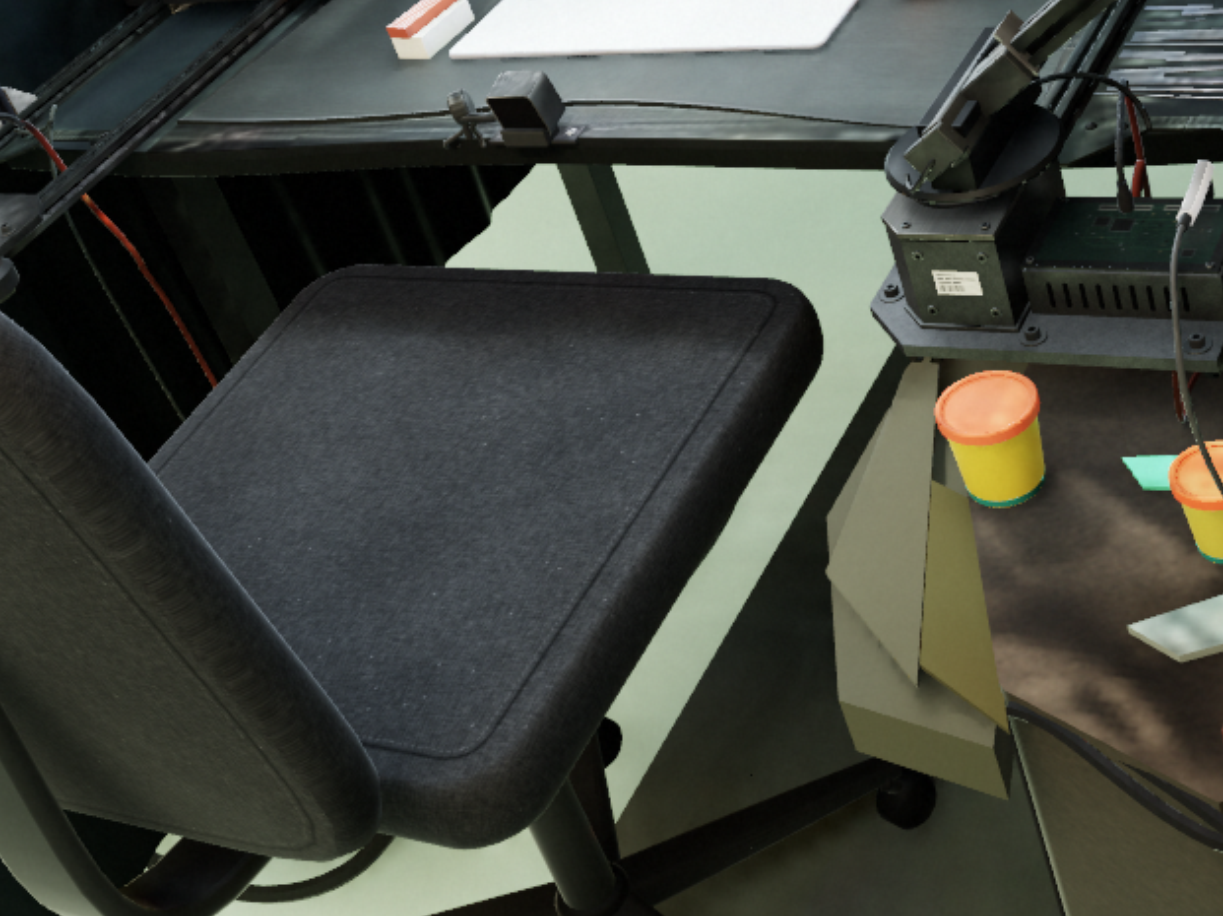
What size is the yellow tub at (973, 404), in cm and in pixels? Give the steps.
Real size ≈ 8.8 cm
Opposite edges: (984, 372), (996, 507)
Size in the image = √((996 − 984)² + (507 − 372)²) = 136 px
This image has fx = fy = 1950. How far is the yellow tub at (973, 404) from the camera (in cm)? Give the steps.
Distance from the camera = focal length × real size ÷ size in the image = 1950 × 8.8 ÷ 136 = 126.2 cm
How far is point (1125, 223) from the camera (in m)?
1.091
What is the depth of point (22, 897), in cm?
188.4
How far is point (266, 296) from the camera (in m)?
2.029
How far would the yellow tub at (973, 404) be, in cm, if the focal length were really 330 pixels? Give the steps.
Distance from the camera = focal length × real size ÷ size in the image = 330 × 8.8 ÷ 136 = 21.4 cm
